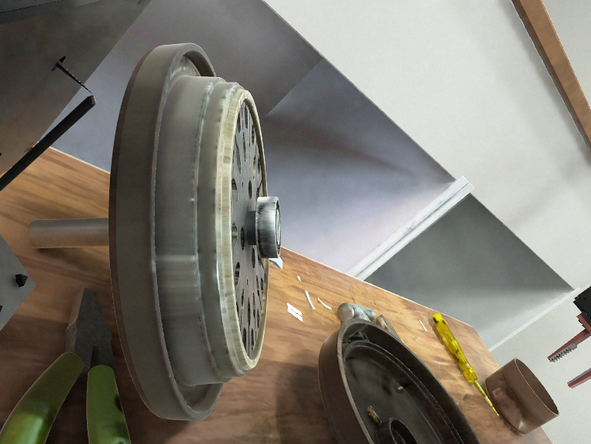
Q1. Camera distance of the fan motor near column 192, row 138, in millimeters? Return JSON.
A1. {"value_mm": 247}

Q2. What is the depth value of the point at column 479, row 223, in millimeters? Return JSON.
A2. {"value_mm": 1425}

Q3. distance the fan motor near column 192, row 138 and the point at column 102, row 282
(in millimeters) Return JSON.
A3. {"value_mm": 153}

